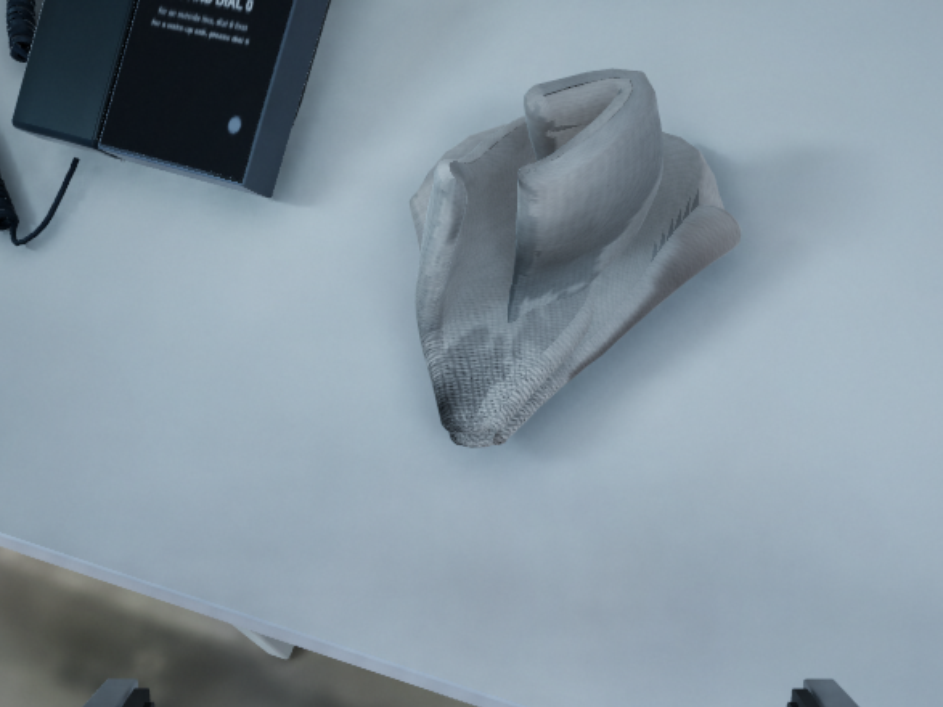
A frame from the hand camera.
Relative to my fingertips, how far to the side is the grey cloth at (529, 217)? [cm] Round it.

2 cm right

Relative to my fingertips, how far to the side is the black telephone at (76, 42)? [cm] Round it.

15 cm left

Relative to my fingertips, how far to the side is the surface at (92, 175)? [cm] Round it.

16 cm left

